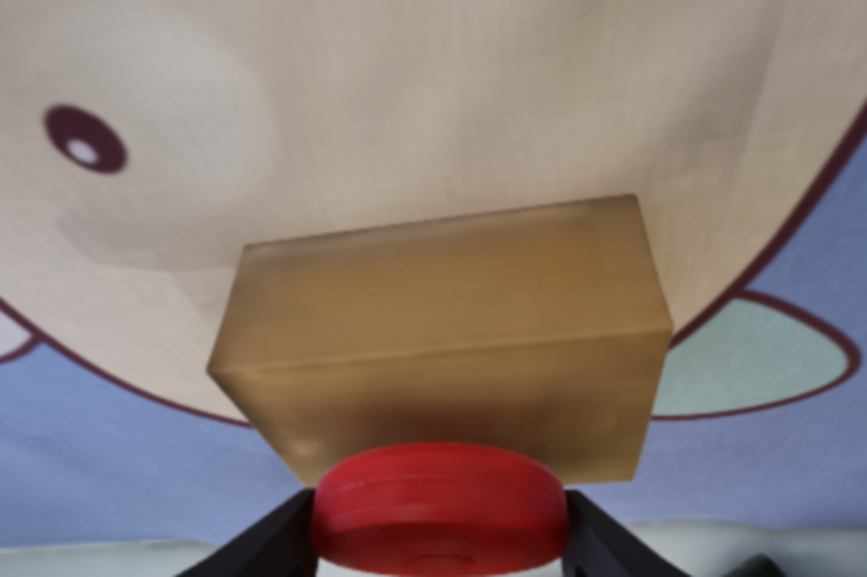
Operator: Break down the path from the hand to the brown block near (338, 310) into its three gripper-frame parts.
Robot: Left 2.0cm, then up 4.2cm, then forward 0.9cm.
